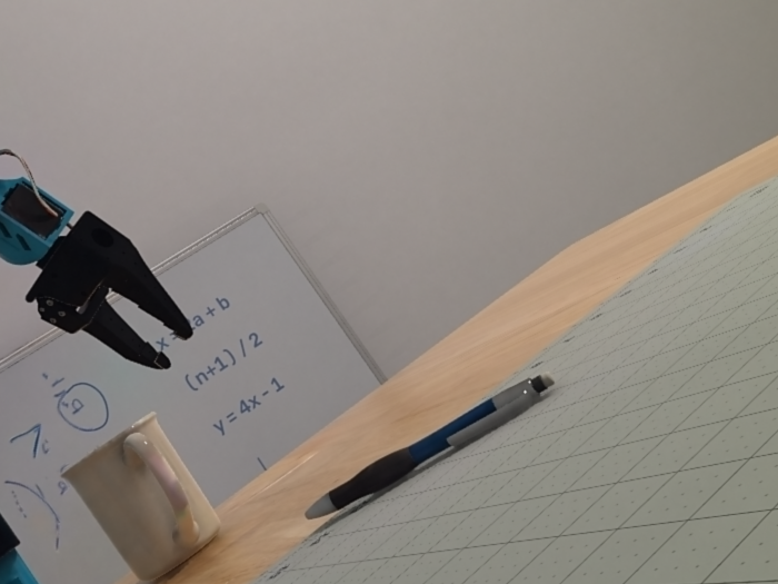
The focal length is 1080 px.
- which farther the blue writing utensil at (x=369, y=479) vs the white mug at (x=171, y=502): The white mug
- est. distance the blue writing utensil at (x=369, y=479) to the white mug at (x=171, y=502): 22.8 cm
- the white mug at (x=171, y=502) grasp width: 6.9 cm
